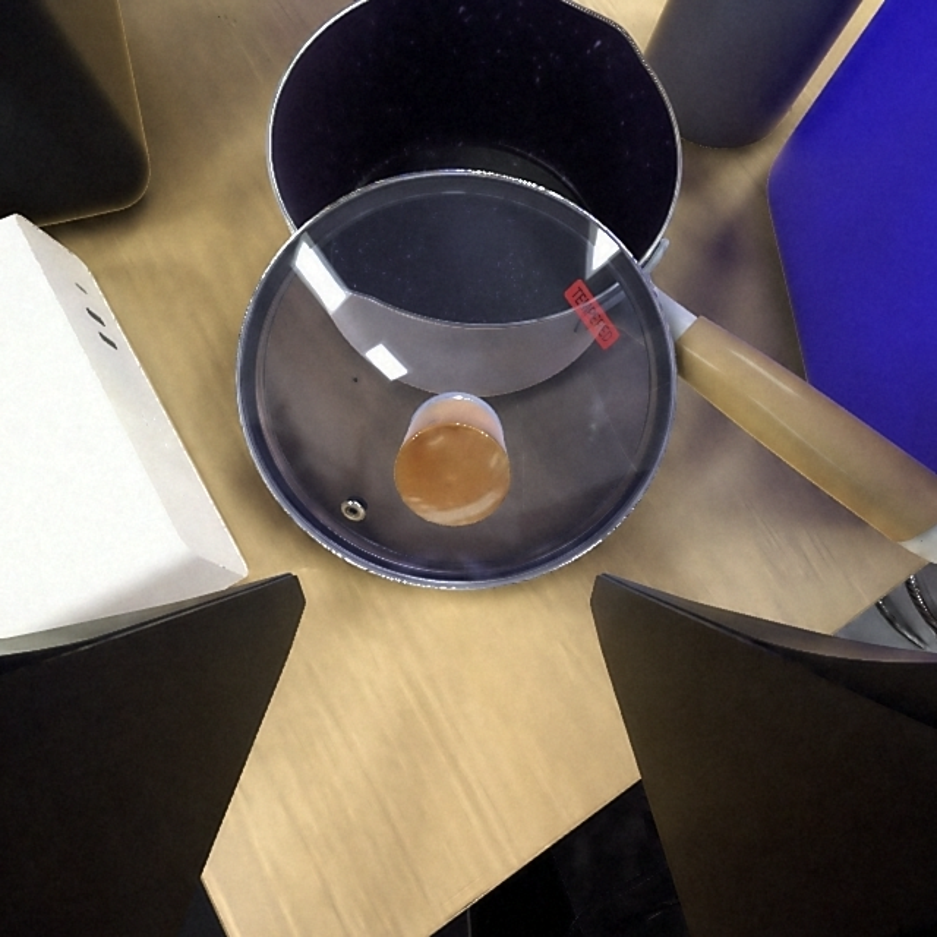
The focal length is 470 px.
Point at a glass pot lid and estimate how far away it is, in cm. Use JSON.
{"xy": [450, 445], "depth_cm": 13.8}
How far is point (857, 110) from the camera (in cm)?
20.9
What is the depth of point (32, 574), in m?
0.17
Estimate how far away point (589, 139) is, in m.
0.24
